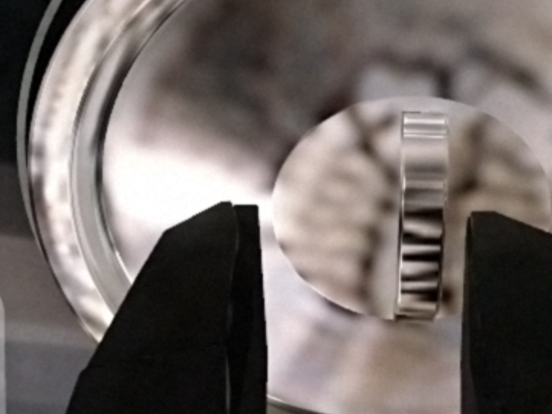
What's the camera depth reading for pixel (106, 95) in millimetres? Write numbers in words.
One hundred sixty-four millimetres
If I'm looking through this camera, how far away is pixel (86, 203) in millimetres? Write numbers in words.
One hundred seventy-four millimetres
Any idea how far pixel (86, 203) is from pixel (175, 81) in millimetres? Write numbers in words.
Twenty-three millimetres
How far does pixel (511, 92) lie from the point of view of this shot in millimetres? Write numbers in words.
One hundred fifty-eight millimetres
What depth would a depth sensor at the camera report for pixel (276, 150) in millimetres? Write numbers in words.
One hundred sixty-five millimetres
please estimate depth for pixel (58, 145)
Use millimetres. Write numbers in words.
One hundred sixty-seven millimetres
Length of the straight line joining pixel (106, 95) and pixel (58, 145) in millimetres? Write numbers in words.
Nine millimetres
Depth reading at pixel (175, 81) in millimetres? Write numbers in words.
One hundred sixty-two millimetres
